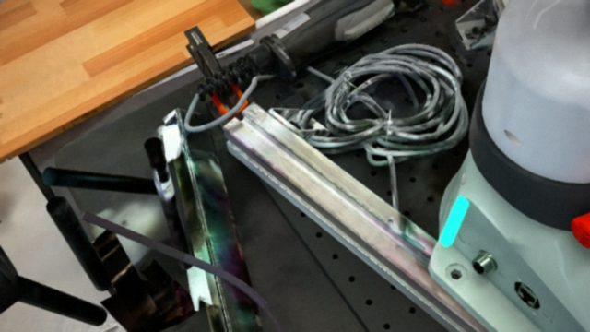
Query: Is point <162, 32> set back farther from the camera than the coiled grey cable at <383, 127>? (Y/N)
Result: Y
Query: How far does point <346, 278> lie from the point of view of this shot?
Result: 26 in
Query: I'd like to know the distance between point <346, 278> and point <377, 92>.
Result: 8 in
Query: I'm checking: point <279, 174> further than 52 in from the camera? (Y/N)
Result: N
Query: Which is nearer in depth, point <511, 184> or point <180, 170>?
Result: Point <511, 184>
Query: Taking depth into account, what's the distance between point <279, 174> and the coiled grey cable at <383, 127>?
Result: 4 in
